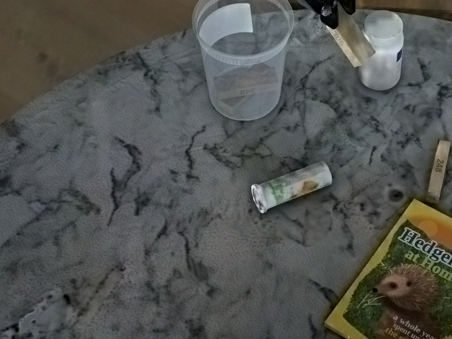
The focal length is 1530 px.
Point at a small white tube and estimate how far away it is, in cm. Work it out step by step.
Position in the image: (285, 193)
Edges: (274, 192), (330, 171)
Size in pixels = sqrt((330 - 274)**2 + (192 - 171)**2) = 60 px
Real size ~ 7.0 cm
Distance = focal length * real size / size in pixels = 1530 * 7.0 / 60 = 178.5 cm
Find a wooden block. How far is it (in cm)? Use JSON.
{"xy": [348, 42], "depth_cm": 165.7}
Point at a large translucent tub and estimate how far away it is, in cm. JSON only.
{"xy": [238, 45], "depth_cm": 185.4}
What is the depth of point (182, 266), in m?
1.688
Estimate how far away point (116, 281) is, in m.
1.670
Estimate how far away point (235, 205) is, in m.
1.746
